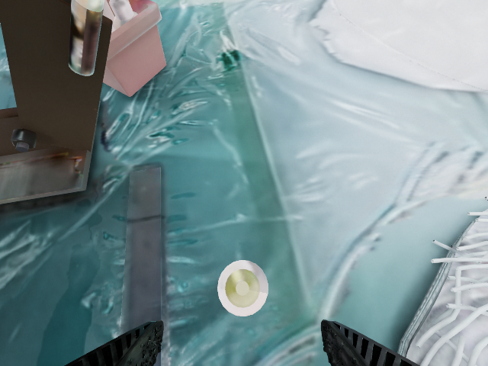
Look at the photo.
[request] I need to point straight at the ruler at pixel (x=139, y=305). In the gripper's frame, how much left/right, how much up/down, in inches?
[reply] Left 3.9 in, then down 3.3 in.
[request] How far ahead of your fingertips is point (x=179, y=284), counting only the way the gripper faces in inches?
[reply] 4.7 in.
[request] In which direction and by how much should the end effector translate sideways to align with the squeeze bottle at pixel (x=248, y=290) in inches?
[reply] Right 0.1 in.
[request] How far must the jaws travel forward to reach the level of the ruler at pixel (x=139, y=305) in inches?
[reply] 4.2 in.
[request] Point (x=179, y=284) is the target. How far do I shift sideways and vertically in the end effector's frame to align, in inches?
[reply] Left 2.5 in, then down 2.7 in.
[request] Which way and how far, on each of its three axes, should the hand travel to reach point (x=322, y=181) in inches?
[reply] Right 3.8 in, then up 1.0 in, then forward 7.2 in.
